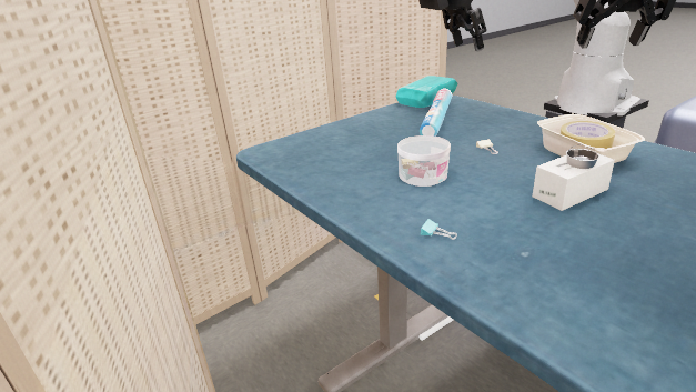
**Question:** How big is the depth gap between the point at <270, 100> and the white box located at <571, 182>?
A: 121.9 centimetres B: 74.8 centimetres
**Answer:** B

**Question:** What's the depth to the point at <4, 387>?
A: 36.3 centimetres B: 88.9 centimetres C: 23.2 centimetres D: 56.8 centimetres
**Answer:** A

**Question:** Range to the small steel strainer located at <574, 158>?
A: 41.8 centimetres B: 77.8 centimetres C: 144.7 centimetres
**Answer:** B

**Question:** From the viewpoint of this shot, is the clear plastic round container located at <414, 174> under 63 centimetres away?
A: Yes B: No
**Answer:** B

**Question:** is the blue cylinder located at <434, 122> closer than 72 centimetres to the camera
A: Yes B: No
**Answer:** B

